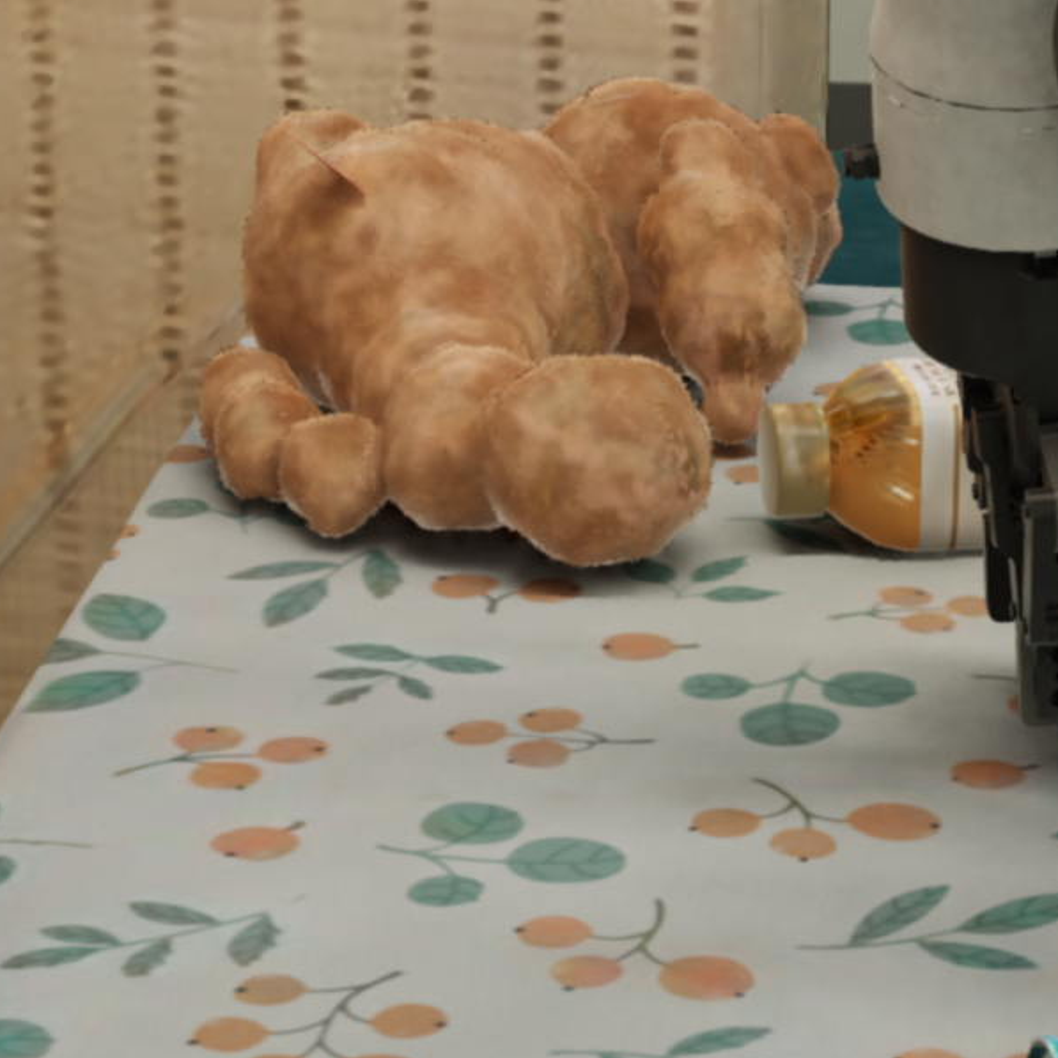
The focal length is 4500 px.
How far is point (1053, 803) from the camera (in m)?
1.35
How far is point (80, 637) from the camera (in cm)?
146.7
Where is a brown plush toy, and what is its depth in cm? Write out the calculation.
Pixel: (555, 371)
Edges: (239, 275), (802, 344)
Size in the image = √((802 - 239)² + (344 - 275)²) = 567 px
Physical size ≈ 20.7 cm
Depth = focal length · physical size / size in the image = 4500 · 20.7 / 567 = 164.3 cm
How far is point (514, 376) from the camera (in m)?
1.54
